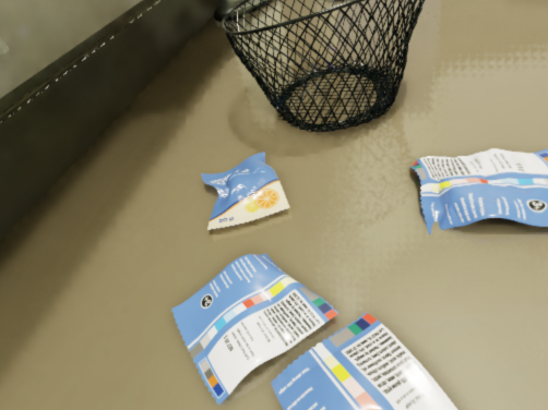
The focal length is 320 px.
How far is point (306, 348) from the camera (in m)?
0.18
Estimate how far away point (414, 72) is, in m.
0.33
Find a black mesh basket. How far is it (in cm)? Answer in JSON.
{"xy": [413, 17], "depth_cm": 24.1}
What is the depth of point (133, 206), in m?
0.33
